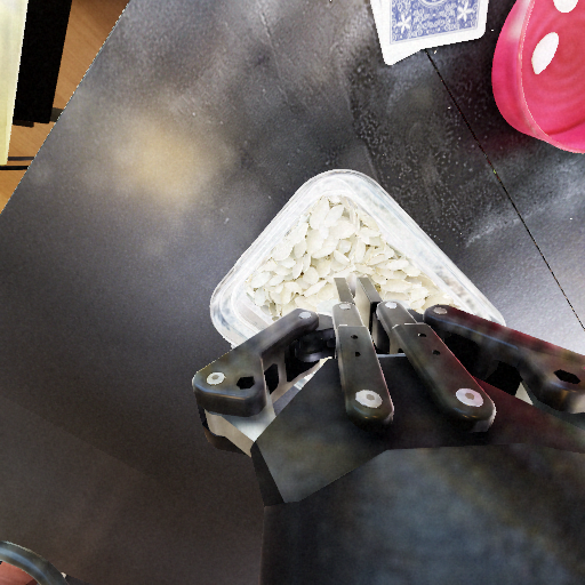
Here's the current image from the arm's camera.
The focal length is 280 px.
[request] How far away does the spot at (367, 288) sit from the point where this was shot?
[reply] 149 millimetres
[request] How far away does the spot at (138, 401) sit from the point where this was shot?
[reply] 326 millimetres
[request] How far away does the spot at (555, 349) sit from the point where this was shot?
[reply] 93 millimetres
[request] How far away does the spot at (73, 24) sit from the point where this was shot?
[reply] 749 millimetres
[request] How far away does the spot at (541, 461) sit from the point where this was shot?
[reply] 35 millimetres
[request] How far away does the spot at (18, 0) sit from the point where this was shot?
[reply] 202 millimetres
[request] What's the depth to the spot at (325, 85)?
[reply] 193 millimetres
